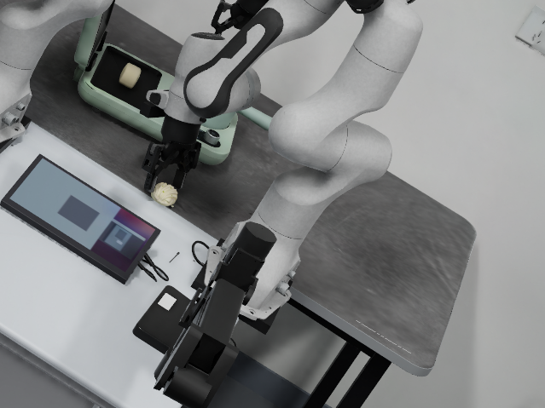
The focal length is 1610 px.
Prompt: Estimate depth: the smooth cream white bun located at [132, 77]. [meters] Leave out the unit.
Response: 3.51

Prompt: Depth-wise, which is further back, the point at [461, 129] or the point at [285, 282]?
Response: point at [461, 129]

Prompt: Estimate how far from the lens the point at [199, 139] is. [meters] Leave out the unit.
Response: 3.48

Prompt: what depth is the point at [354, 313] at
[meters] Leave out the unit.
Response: 3.32

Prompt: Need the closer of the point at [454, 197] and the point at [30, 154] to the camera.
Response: point at [30, 154]

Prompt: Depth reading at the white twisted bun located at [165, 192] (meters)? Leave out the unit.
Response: 3.27

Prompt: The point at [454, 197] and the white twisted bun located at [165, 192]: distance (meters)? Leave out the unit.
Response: 0.97

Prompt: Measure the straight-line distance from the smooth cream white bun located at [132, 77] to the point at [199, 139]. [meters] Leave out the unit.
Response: 0.20

